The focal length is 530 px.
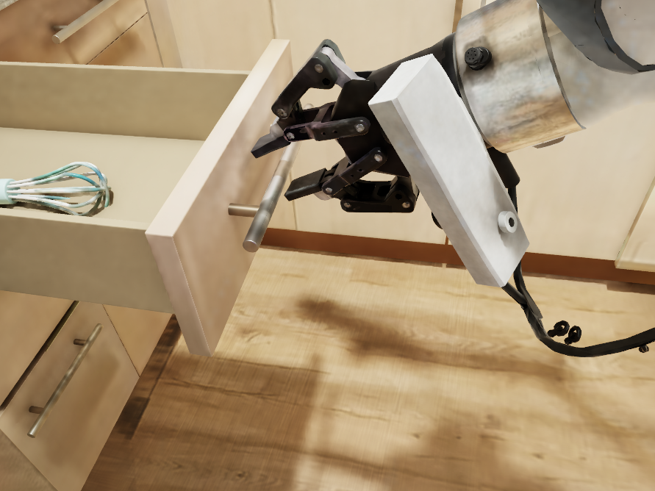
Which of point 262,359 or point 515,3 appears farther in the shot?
point 262,359

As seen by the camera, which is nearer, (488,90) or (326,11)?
(488,90)

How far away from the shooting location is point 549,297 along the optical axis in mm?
1357

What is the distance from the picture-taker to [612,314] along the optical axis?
51.57 inches

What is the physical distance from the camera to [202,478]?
1.049m

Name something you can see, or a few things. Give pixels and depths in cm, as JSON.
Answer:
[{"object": "whisk", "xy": [4, 192], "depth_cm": 50.5}]

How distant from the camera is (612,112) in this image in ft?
0.961

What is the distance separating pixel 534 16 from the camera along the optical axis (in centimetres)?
27.4

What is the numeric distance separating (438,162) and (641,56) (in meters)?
0.093

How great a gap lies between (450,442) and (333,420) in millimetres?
243

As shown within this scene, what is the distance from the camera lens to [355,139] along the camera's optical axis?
0.378 metres

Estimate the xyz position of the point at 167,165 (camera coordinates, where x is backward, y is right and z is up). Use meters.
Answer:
(-0.561, -0.170, 0.085)

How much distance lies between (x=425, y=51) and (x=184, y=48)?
0.893m

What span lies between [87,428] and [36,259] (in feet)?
2.034

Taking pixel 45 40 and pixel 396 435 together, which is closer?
pixel 45 40

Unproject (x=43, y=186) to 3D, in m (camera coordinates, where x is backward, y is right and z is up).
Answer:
(-0.543, -0.295, 0.061)

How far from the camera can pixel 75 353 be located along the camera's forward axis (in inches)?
33.71

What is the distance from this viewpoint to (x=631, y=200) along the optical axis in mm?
1142
